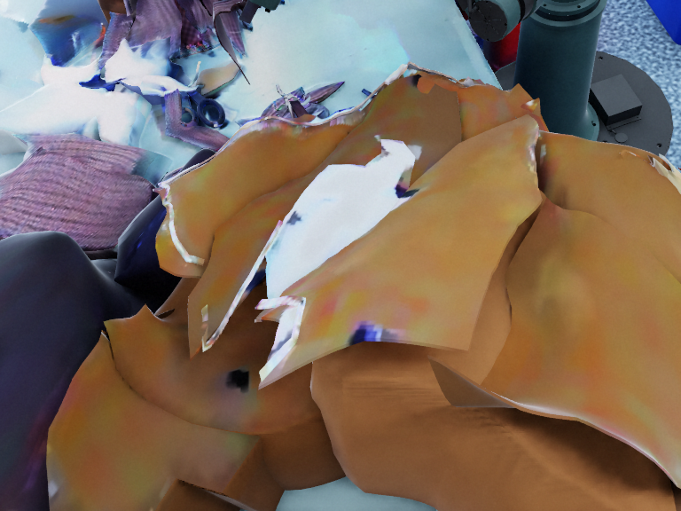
Would you say the purple strip near (224,43) sits under 210 centimeters away from the camera?
A: Yes
B: No
A
Would you say the tan scrap near (225,74) sits under 80 centimeters away from the camera?
A: Yes
B: No
B
Would you say the surface at (434,121) sits under 200 centimeters away from the camera?
A: Yes
B: No
A
Would you say the surface at (358,83) sits under 70 centimeters away from the camera?
A: Yes
B: No
B
Would you say the surface at (617,499) sits under 20 centimeters away from the camera?
A: Yes
B: No
B
Would you say the surface at (194,304) sits under 200 centimeters away from the camera?
A: Yes
B: No
A
How far into the scene is the surface at (220,465), counting from the camera?
A: 142.3 centimeters
B: 289.7 centimeters
C: 69.9 centimeters
D: 34.4 centimeters
C
